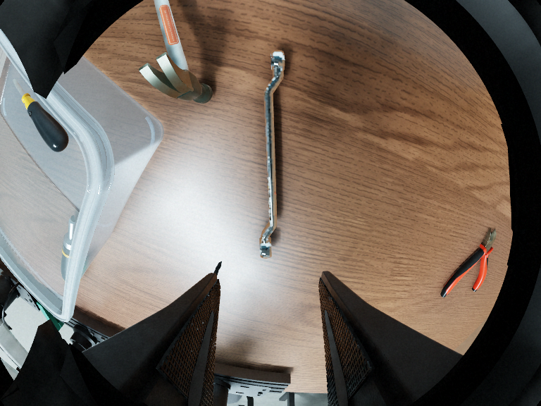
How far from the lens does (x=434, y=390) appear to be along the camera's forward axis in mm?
9

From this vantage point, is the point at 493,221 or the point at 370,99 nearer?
the point at 370,99

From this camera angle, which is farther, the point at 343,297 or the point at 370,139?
the point at 370,139

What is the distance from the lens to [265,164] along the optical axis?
0.18 meters

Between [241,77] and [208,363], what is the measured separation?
0.558 ft

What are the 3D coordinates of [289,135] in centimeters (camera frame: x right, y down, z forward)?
(1.4, -5.0, 16.7)

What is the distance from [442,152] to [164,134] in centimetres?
24.2

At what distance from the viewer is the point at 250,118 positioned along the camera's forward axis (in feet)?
0.53

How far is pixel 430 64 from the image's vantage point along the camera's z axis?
5.33 inches

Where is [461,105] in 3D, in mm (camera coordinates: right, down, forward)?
(174, -89, 146)

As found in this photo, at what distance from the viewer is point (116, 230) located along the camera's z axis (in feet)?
0.68

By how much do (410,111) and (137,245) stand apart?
0.944ft

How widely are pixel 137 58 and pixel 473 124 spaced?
307 mm

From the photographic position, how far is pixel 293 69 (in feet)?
0.48

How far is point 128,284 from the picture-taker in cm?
24.0

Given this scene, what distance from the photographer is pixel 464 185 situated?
17.8cm

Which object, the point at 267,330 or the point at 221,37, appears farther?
the point at 267,330
